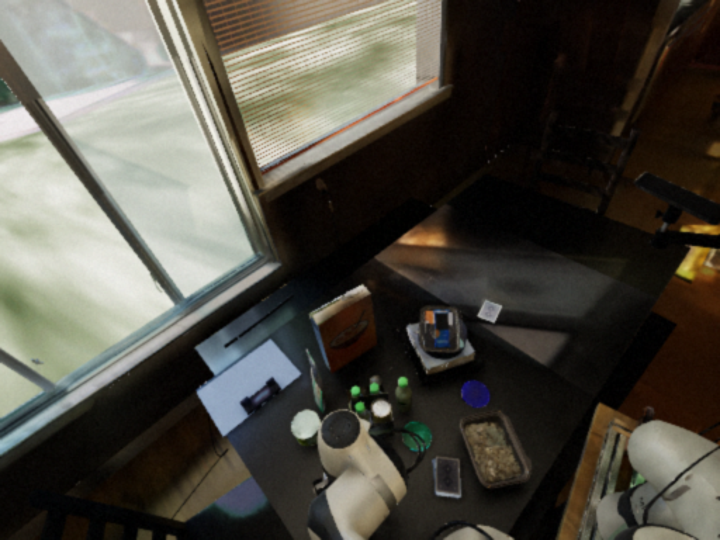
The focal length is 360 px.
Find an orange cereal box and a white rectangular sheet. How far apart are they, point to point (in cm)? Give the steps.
Orange cereal box: pixel (350, 324), depth: about 113.8 cm
White rectangular sheet: pixel (253, 370), depth: about 128.0 cm
Difference across the image: about 39.3 cm
Depth difference = 128.0 - 113.8 = 14.2 cm
Distance = sqrt(difference across the image^2 + depth difference^2) = sqrt(39.3^2 + 14.2^2) = 41.8 cm
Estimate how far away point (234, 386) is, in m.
1.246
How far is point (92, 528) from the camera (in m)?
0.896
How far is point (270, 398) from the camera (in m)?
1.199
